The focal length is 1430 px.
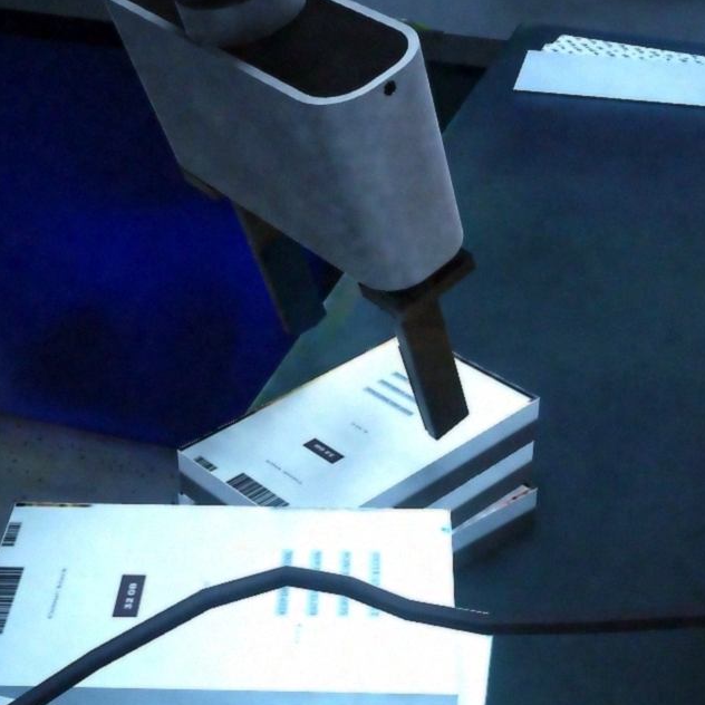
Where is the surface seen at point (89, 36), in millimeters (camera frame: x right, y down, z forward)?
(-381, -459, 2079)

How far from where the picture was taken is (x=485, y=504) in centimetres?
69.7

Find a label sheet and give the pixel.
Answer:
(587,51)

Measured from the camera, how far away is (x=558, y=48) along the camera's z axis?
4.272 ft

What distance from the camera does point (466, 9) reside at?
1467 millimetres

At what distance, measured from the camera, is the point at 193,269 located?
5.550 feet

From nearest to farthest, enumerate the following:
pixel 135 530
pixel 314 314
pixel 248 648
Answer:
pixel 248 648 → pixel 135 530 → pixel 314 314

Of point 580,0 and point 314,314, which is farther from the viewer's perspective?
point 580,0

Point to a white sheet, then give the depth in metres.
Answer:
[695, 87], 1.217 metres

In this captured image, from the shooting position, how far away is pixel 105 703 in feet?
1.423

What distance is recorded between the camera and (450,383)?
59.7 cm

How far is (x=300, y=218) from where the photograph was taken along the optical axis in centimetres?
53.8

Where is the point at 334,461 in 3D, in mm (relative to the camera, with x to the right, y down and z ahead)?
(-8, 49, 649)

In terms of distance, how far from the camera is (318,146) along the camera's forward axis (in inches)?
18.97

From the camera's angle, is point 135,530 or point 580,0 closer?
point 135,530

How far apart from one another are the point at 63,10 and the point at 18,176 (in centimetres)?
24.9

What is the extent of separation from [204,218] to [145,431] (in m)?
0.324

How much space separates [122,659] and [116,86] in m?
1.252

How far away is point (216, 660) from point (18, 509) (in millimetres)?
106
